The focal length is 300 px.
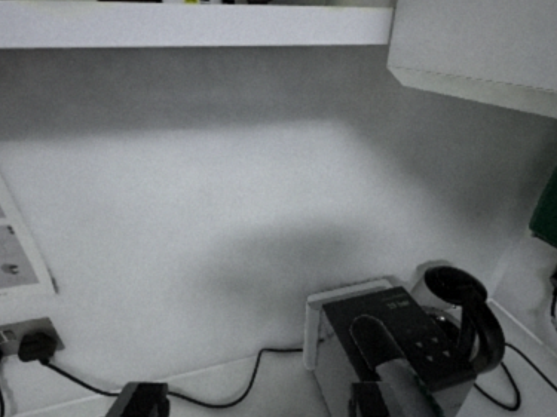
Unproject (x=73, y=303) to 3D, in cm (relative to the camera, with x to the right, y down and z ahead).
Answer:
(-34.9, 16.2, 51.9)

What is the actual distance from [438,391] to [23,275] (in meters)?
0.640

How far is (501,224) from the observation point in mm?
718

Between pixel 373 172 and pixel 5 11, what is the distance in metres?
0.508

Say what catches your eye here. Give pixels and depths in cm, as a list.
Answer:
- water tank [311,321]: 59.1 cm
- double wall socket [11,346]: 52.6 cm

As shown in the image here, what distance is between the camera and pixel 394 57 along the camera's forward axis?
0.175 m

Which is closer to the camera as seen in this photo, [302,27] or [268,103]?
[302,27]

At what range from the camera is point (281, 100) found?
0.442 meters

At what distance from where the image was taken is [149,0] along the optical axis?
0.267 m

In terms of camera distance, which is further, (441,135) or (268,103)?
(441,135)

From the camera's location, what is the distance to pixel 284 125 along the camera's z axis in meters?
0.462

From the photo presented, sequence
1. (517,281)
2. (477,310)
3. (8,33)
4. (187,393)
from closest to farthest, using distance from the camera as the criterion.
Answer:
1. (8,33)
2. (477,310)
3. (187,393)
4. (517,281)

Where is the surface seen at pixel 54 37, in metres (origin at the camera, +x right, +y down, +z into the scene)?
(-0.102, -0.078, 0.139)

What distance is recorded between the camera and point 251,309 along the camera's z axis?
0.638m

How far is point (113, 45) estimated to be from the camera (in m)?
0.146

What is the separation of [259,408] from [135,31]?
0.688 m

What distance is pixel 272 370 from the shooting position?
693 millimetres

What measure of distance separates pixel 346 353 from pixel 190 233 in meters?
0.315
